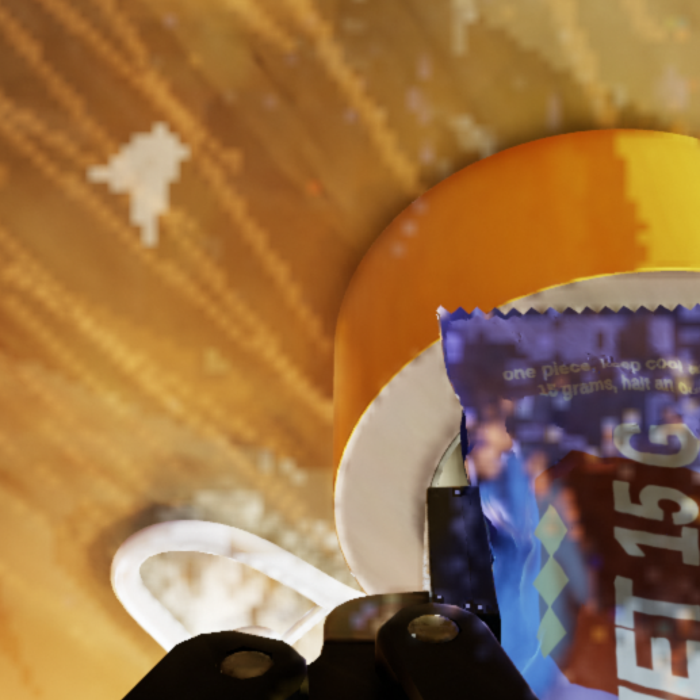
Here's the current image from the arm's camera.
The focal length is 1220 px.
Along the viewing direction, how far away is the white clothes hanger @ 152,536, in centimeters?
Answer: 31 cm.
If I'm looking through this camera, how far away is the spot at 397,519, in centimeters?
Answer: 25 cm.
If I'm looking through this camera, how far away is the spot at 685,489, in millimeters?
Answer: 156 mm.
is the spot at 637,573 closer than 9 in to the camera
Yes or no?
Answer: Yes.
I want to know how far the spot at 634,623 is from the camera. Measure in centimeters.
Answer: 15 cm.
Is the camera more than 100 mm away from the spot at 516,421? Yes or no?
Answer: Yes.
